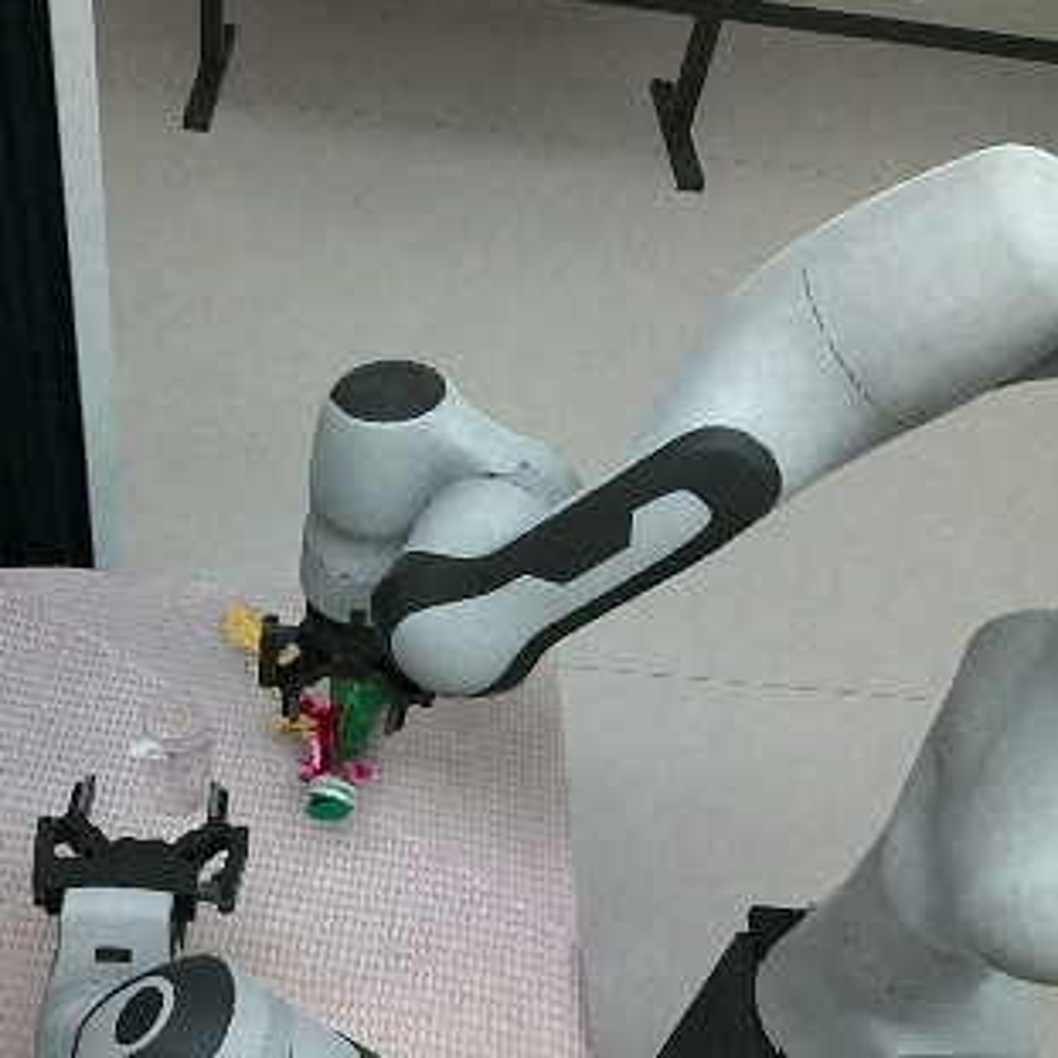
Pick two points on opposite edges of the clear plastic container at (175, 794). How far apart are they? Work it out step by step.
True size ≈ 5.8 cm
Edge pixels: (142, 751), (214, 751)
Apparent size = 214 - 142 = 72 px
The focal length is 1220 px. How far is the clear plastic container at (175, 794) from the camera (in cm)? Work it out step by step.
Distance from the camera = focal length · true size / apparent size = 1220 · 5.8 / 72 = 98.3 cm
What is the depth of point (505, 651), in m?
0.67
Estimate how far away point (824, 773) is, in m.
2.06
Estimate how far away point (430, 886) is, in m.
1.03
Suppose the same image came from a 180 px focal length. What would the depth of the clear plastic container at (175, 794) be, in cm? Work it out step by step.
Distance from the camera = focal length · true size / apparent size = 180 · 5.8 / 72 = 14.5 cm
